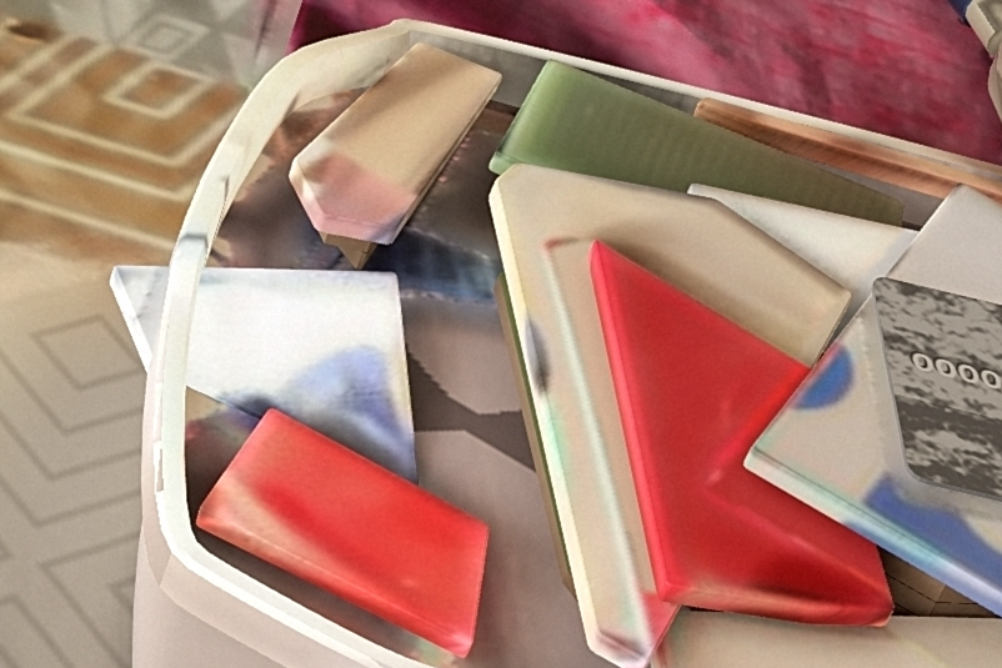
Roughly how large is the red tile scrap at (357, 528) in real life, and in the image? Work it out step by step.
True size ~ 4.3 cm
Edge pixels: (230, 464), (479, 589)
Size in the image = sqrt((479 - 230)**2 + (589 - 464)**2) = 279 px
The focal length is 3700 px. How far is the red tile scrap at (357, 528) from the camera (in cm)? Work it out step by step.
Depth = focal length * true size / size in the image = 3700 * 4.3 / 279 = 57.0 cm
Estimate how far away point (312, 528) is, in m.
0.568
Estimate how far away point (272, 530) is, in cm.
56.6
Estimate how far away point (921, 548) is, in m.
0.575
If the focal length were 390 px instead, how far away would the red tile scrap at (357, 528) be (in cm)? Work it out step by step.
Depth = focal length * true size / size in the image = 390 * 4.3 / 279 = 6.0 cm
